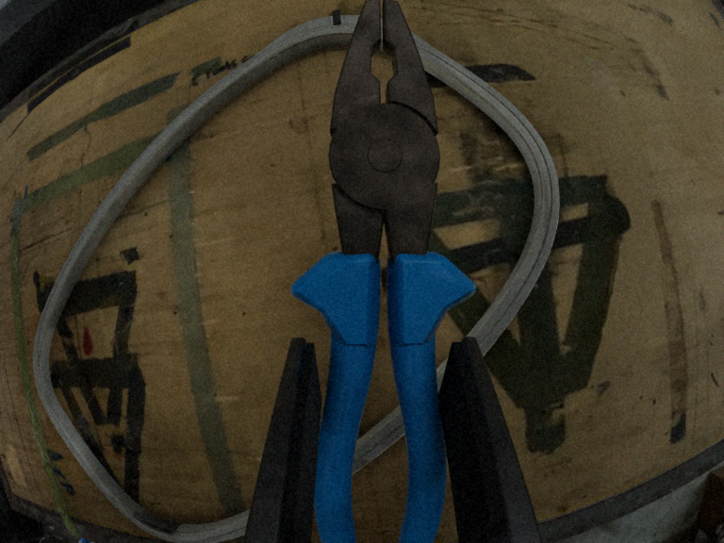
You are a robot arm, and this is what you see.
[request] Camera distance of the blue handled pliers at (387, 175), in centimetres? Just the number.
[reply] 9.5
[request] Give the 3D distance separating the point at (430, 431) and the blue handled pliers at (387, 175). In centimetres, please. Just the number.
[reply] 7.7
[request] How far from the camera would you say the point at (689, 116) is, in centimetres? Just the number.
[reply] 16.7
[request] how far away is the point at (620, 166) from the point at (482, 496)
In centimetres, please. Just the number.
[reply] 19.9
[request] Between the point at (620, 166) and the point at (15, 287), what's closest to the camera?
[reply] point at (620, 166)
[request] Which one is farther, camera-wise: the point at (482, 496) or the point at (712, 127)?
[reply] point at (712, 127)
